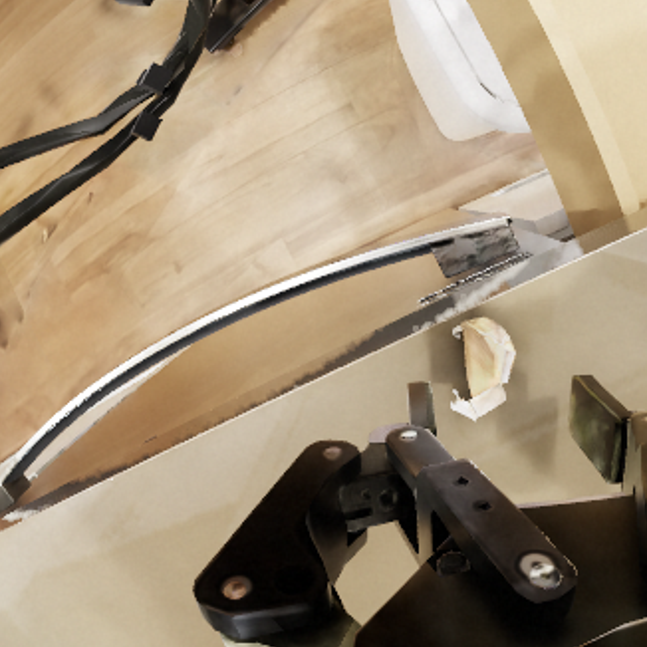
> Give the depth of the surface at (64,221) relative to the camera. (Unit: m) No need to be exact. Leave out the unit.
1.21
> Which is at less depth: the surface at (120,106) or the surface at (112,183)?
surface at (120,106)
> Find which of the surface at (96,644) and the surface at (483,505) lies farther from the camera.
surface at (96,644)
> How far is the surface at (483,505) to the surface at (112,183)? (Unit: m) No need to be exact. Leave out the unit.
1.29
> Camera-to-surface at (231,155) range? (Unit: m) No need to be exact. Leave out the unit.
1.10
